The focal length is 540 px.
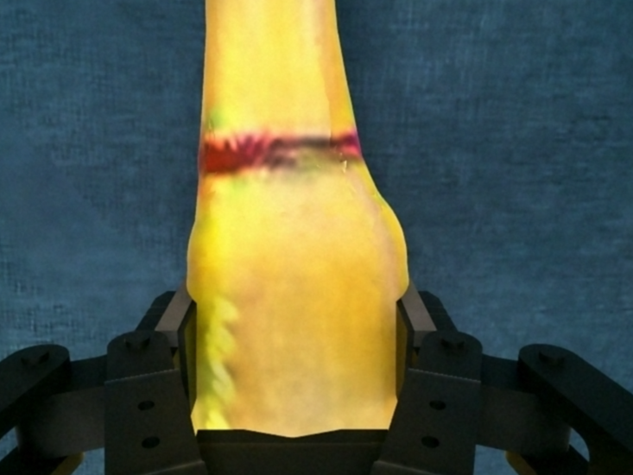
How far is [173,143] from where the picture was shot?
183 millimetres

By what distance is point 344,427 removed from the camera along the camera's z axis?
12.5cm

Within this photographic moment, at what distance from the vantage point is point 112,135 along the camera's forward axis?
0.596 ft

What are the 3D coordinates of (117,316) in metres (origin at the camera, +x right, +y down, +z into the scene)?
(-0.075, 0.030, 0.203)

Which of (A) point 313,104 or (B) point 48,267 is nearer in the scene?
(A) point 313,104

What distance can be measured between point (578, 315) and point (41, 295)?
0.201 metres

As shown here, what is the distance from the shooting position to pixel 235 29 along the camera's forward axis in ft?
0.405

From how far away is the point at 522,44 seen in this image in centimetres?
17.3

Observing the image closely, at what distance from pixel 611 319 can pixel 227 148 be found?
161 millimetres

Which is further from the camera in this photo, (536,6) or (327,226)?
(536,6)

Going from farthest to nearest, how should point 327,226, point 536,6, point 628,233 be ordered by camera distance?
point 628,233 > point 536,6 > point 327,226

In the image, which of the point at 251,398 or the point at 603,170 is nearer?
the point at 251,398

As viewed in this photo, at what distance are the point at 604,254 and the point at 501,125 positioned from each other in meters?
0.062

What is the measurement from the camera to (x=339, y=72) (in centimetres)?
13.2

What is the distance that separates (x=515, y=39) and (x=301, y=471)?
0.151 metres

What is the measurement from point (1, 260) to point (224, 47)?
12.8 centimetres

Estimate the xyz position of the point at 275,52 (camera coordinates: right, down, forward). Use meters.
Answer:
(-0.009, -0.042, 0.122)

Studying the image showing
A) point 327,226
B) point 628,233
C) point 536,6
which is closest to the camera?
point 327,226

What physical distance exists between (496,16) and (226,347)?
131mm

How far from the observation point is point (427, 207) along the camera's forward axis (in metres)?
0.190

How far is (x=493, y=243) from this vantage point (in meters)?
0.195

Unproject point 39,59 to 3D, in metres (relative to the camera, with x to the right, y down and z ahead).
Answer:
(-0.090, -0.058, 0.174)

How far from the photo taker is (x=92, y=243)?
0.194m
